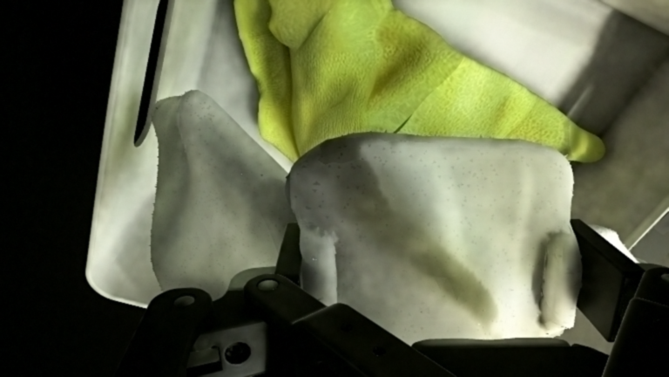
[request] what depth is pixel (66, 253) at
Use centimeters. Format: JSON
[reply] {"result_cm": 51.2}
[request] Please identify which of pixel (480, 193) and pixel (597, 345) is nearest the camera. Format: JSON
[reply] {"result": "pixel (480, 193)"}
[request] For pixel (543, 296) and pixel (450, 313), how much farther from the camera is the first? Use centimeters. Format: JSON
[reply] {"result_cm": 2.4}
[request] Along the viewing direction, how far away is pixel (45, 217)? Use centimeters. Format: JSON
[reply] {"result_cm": 48.4}
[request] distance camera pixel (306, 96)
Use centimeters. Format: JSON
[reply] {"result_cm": 37.0}
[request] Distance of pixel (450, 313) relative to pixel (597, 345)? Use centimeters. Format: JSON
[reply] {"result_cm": 32.5}
